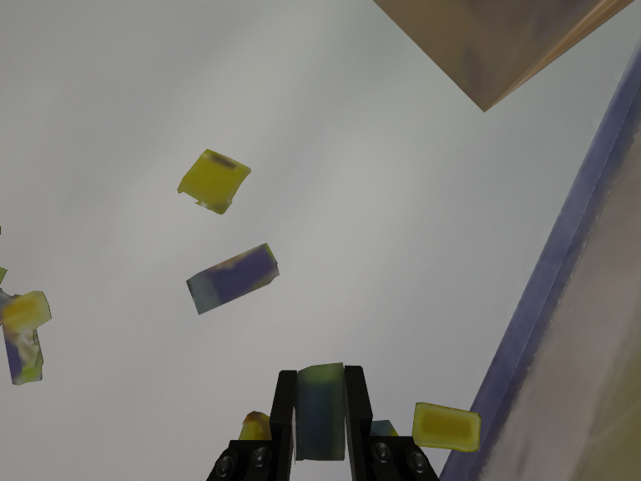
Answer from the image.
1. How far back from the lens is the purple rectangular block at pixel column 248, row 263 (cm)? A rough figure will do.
Maybe 15 cm.
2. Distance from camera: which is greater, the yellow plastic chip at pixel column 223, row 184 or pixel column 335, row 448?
The yellow plastic chip at pixel column 223, row 184, I'd say.
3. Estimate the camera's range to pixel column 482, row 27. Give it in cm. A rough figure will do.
14 cm or so.
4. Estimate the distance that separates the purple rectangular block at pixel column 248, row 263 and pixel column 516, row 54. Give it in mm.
I'd say 199 mm.
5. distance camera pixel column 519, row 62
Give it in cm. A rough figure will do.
Depth: 13 cm.
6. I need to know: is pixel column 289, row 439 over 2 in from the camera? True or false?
true
